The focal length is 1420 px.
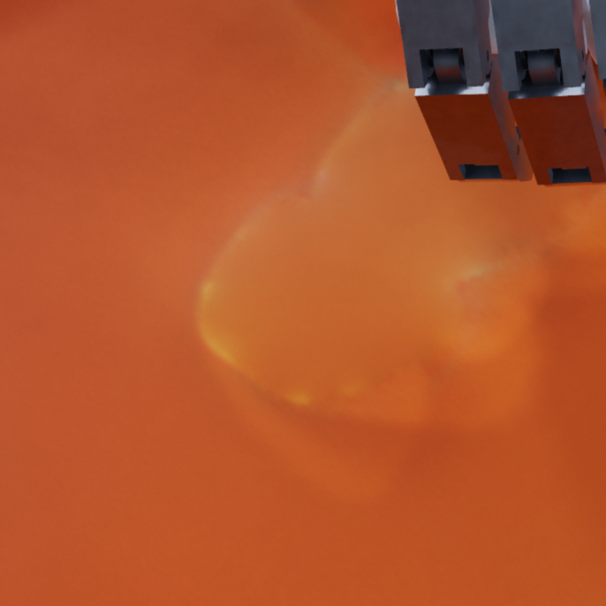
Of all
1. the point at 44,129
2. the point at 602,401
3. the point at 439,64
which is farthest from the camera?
the point at 44,129

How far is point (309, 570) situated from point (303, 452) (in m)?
0.048

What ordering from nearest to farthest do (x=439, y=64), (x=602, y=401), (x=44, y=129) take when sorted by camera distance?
(x=439, y=64) → (x=602, y=401) → (x=44, y=129)

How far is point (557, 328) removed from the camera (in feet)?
1.955

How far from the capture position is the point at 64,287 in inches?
24.74

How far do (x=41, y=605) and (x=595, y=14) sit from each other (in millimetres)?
321

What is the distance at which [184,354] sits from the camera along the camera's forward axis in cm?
61.1

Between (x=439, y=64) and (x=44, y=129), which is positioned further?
(x=44, y=129)

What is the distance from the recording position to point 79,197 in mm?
642

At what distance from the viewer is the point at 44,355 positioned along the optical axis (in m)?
0.619

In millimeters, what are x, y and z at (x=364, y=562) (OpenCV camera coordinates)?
(25, 103, 573)

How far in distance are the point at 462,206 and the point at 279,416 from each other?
0.122m

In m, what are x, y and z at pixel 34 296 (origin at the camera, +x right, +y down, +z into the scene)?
(-0.118, -0.003, 0.629)

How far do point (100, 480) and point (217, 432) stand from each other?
52 millimetres

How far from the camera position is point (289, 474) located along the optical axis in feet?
1.931

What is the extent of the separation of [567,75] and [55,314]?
0.264 m

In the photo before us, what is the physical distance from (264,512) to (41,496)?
0.094 metres

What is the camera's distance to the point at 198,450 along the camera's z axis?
597mm

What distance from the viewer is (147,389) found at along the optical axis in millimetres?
608

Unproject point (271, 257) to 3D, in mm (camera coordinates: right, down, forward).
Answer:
(-14, -20, 622)

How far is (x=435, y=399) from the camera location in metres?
0.592

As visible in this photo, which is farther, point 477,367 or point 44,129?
point 44,129
